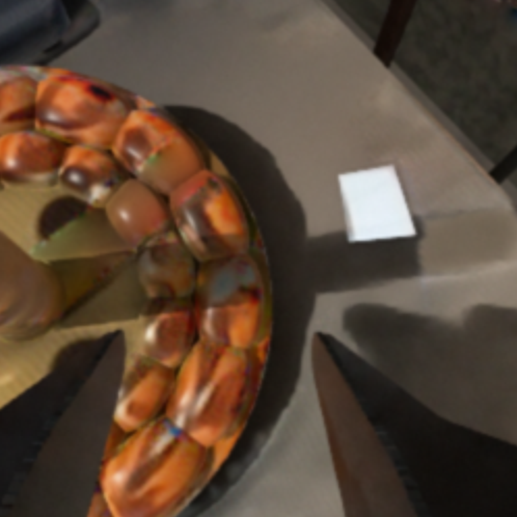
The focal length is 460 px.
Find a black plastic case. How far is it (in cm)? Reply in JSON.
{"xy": [1, 21], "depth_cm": 16.4}
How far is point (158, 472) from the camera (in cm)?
10.5
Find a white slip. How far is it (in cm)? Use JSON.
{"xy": [383, 214], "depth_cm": 14.8}
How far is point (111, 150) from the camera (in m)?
0.126
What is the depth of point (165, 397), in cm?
11.2
